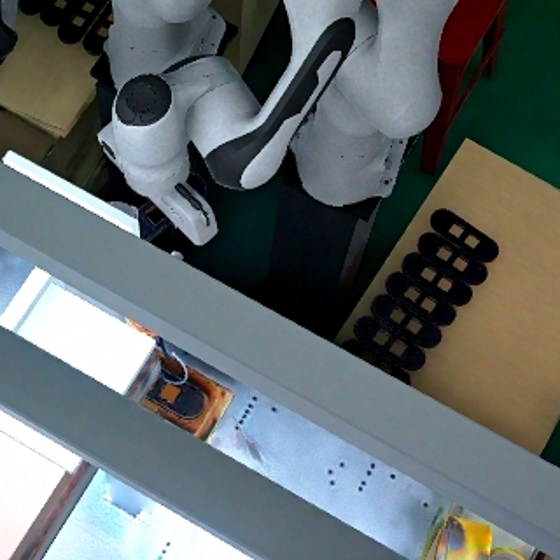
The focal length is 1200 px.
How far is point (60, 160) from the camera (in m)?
2.294
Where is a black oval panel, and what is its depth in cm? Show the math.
Position in the image: (469, 275)
Edges: (419, 238), (486, 279)
Apparent size = √((486 - 419)² + (279 - 238)²) = 79 px
Actual size ≈ 14.1 cm
Distance = focal length · actual size / apparent size = 1200 · 14.1 / 79 = 214.2 cm
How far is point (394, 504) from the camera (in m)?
1.682
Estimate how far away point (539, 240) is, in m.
2.196
